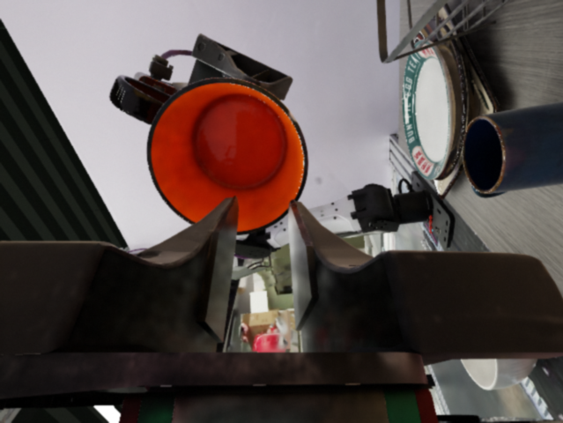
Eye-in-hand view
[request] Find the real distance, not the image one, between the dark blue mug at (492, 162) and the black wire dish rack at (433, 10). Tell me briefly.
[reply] Best guess: 0.141 metres.
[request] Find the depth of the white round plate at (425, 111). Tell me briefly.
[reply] 0.484 metres from the camera.
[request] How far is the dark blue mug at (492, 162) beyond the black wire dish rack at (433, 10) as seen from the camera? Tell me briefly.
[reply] by 0.051 metres
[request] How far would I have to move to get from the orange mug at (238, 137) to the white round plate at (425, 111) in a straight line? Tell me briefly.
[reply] 0.379 metres
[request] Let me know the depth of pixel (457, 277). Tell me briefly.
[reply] Looks like 0.036 metres.
